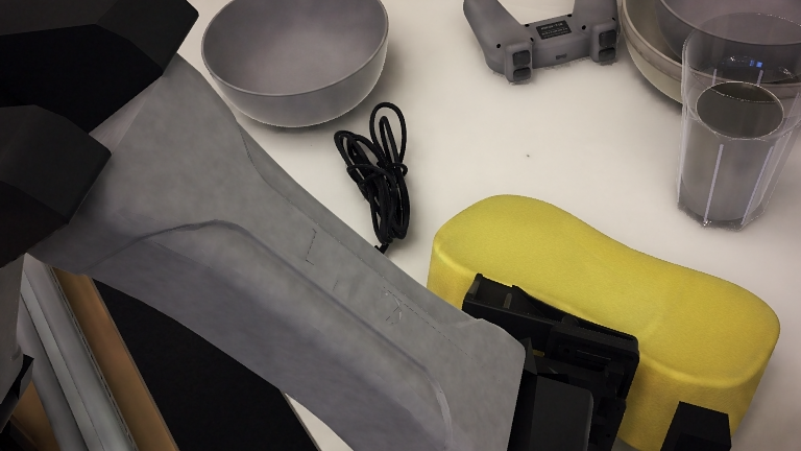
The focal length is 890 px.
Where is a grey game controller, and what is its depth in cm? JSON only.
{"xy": [554, 47], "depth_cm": 81.8}
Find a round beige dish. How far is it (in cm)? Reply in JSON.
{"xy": [660, 75], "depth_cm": 75.2}
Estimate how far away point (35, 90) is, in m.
0.292
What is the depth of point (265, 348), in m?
0.304
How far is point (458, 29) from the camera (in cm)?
88.6
